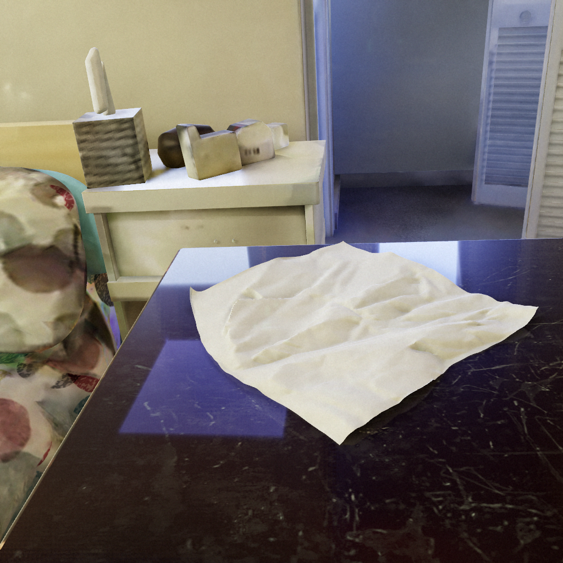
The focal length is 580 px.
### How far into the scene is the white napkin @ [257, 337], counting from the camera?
40.6 cm

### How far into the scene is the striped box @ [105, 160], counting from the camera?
112.0 cm

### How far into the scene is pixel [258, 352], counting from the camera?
39.4 cm

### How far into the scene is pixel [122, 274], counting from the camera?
121.5 cm

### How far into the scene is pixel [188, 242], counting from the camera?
116.6 cm

